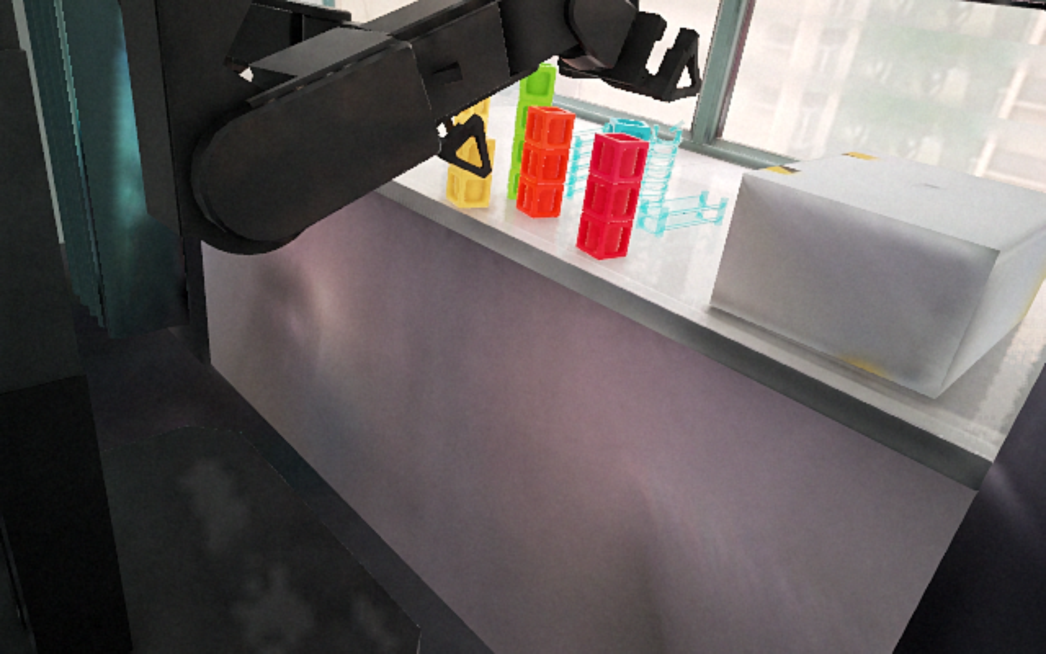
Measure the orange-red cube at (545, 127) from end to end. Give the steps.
True size ≈ 6.0 cm
Edge pixels: (526, 127), (573, 127)
Size in pixels = 573 - 526 = 47 px
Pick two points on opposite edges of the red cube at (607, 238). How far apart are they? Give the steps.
True size ≈ 6.0 cm
Edge pixels: (577, 233), (628, 242)
Size in pixels = sqrt((628 - 577)^2 + (242 - 233)^2) = 52 px
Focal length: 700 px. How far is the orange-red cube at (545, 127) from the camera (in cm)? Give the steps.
Depth = focal length * true size / size in pixels = 700 * 6.0 / 47 = 89.4 cm
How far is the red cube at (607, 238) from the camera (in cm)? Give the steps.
Depth = focal length * true size / size in pixels = 700 * 6.0 / 52 = 80.8 cm
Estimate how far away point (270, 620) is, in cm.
81.9
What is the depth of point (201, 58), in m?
0.392
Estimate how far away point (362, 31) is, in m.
0.485
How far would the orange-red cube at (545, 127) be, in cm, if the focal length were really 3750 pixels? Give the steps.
Depth = focal length * true size / size in pixels = 3750 * 6.0 / 47 = 478.7 cm
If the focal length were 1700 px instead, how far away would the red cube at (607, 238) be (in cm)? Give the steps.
Depth = focal length * true size / size in pixels = 1700 * 6.0 / 52 = 196.2 cm
